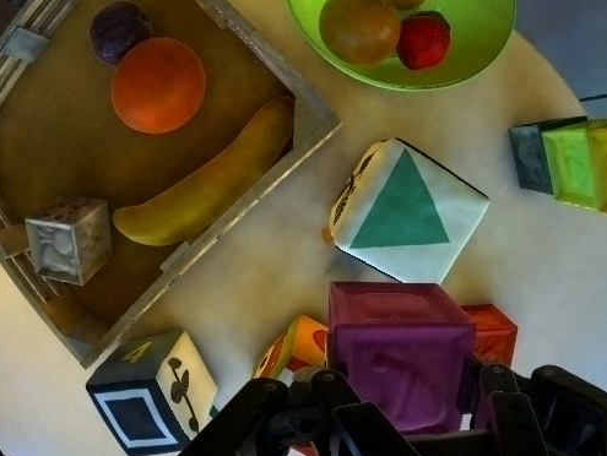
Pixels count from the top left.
### Work out how far the spot at pixel [293, 298] is from the round orange toy @ [156, 97]. (in millimeters) Return JSON.
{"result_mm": 195}

### What distance separates the round orange toy @ [156, 97] from the camera? (in millimeters) Return JSON.
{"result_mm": 229}

### distance from camera to the spot at pixel [500, 133]? (in millimeters) Return JSON.
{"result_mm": 288}

### Where along the depth axis is the orange-brown fruit @ [352, 14], counting from the camera? (in millimeters) Return JSON.
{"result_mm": 217}

### please estimate depth for the gray cube @ [69, 224]
(in millimeters) Return JSON.
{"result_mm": 245}

### I'd like the distance from the camera to the green triangle cube @ [399, 217]. (in millimeters) Return JSON.
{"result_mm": 220}

